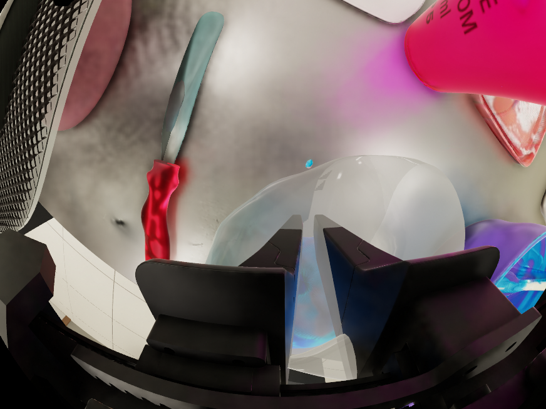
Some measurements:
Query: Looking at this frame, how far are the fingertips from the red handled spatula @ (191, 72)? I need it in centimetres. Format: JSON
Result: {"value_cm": 12.2}
